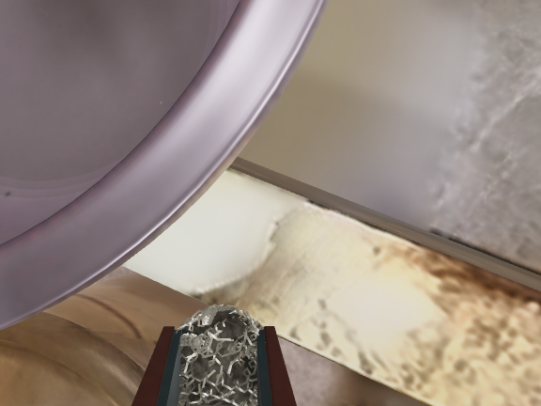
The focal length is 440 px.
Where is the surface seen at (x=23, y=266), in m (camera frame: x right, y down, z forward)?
(-0.081, 0.021, 0.137)

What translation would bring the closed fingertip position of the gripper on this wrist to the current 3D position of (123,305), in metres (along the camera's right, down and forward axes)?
(-0.106, 0.030, 0.195)

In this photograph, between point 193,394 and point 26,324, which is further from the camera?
point 26,324

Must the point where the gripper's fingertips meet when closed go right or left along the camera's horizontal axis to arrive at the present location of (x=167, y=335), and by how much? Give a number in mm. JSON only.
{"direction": "left", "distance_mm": 18}

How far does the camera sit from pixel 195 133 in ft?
0.448

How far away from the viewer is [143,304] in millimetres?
389

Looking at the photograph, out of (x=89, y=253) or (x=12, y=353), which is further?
(x=12, y=353)

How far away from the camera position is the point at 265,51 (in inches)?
5.40

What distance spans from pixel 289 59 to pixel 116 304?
295mm

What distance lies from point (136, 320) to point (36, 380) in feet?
0.334

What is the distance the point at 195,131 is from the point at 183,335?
78 mm

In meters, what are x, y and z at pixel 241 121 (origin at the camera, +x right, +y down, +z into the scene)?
(-0.009, -0.025, 0.136)

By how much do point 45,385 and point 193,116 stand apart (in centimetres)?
21.0

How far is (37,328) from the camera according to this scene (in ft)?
0.812

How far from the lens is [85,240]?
0.448 ft

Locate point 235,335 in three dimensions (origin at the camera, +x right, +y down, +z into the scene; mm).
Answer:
(-13, 49, 162)

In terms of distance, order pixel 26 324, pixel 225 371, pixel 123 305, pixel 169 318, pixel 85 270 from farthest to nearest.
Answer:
pixel 169 318 → pixel 123 305 → pixel 26 324 → pixel 225 371 → pixel 85 270

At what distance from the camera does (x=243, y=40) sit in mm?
138

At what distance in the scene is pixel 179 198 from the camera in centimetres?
13.6

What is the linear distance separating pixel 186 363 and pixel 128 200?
0.214ft

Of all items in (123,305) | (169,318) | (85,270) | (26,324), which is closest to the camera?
(85,270)

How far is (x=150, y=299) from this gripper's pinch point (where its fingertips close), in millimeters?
264

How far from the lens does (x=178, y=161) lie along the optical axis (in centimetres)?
13.6

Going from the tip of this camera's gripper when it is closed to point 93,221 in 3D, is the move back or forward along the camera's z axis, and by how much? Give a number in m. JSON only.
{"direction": "back", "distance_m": 0.034}

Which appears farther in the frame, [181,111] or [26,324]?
[26,324]

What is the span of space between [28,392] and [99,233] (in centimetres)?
18.1

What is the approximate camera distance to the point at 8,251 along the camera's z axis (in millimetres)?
139
